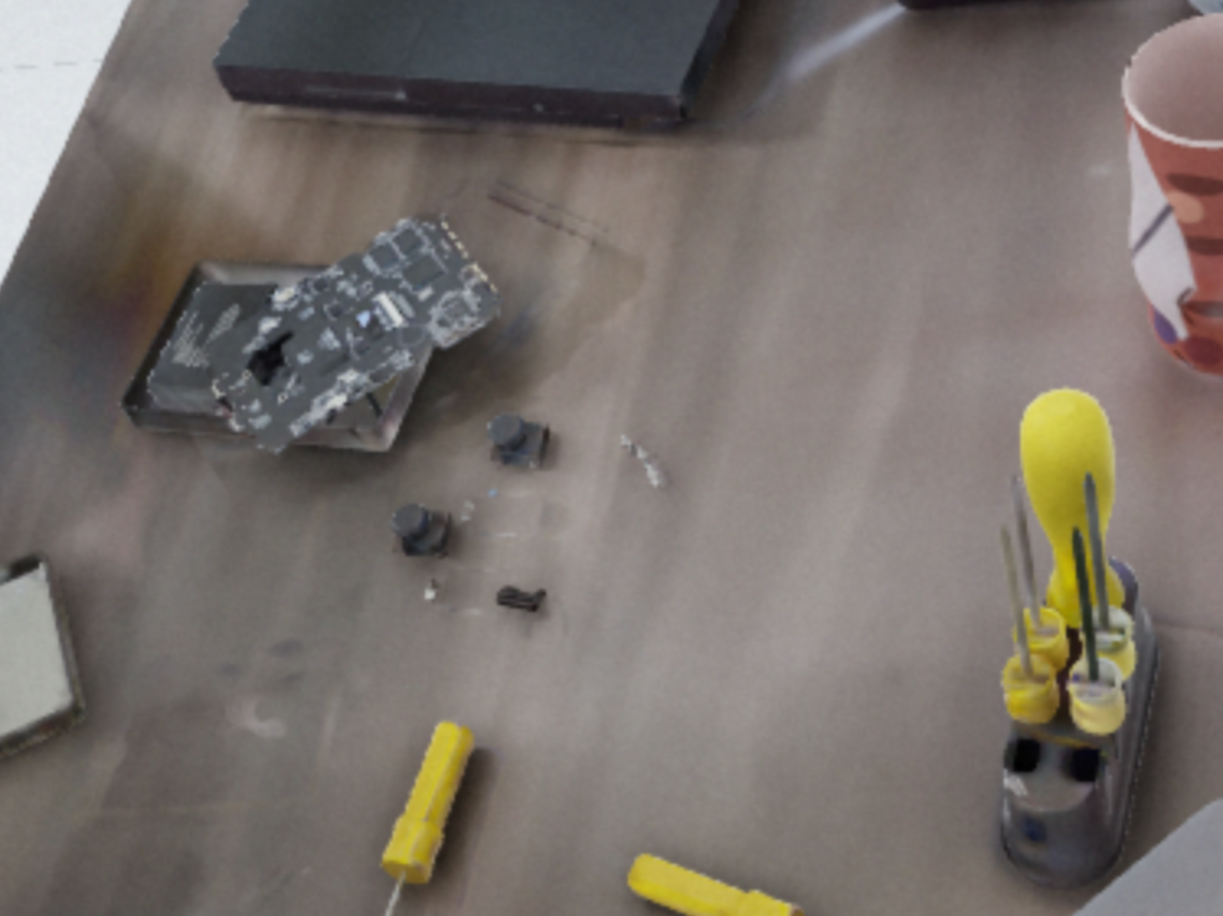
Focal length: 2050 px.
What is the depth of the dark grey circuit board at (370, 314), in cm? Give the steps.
Physical size ≈ 11.4 cm
Opposite edges: (226, 402), (468, 255)
Size in pixels = sqrt((468 - 226)^2 + (402 - 255)^2) = 283 px
Depth = focal length * physical size / size in pixels = 2050 * 11.4 / 283 = 82.6 cm
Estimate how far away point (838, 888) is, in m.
0.657
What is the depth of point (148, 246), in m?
0.936
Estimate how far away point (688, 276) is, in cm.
83.7
